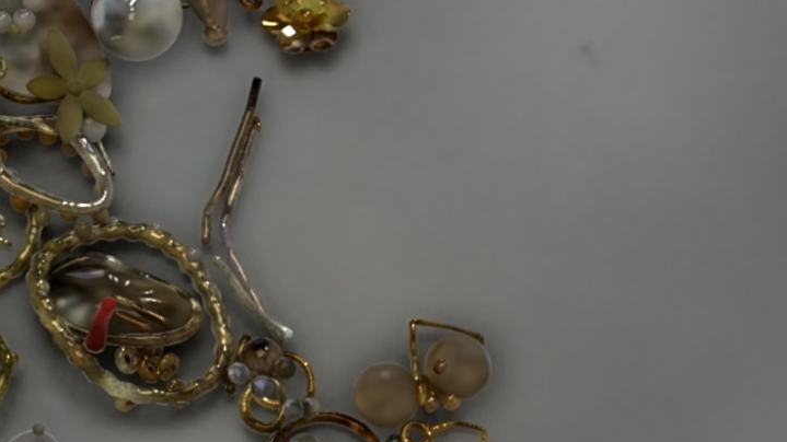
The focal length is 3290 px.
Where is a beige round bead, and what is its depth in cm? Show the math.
Pixel: (458, 374)
Edges: (410, 365), (491, 365)
Size in pixels = 491 − 410 = 81 px
Real size ≈ 1.3 cm
Distance = focal length × real size ÷ size in pixels = 3290 × 1.3 ÷ 81 = 52.8 cm
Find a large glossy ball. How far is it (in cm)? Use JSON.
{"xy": [143, 9], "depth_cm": 56.6}
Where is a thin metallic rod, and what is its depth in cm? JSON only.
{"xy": [238, 176], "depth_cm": 56.8}
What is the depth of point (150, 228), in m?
0.56
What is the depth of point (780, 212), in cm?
56.9
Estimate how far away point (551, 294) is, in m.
0.56
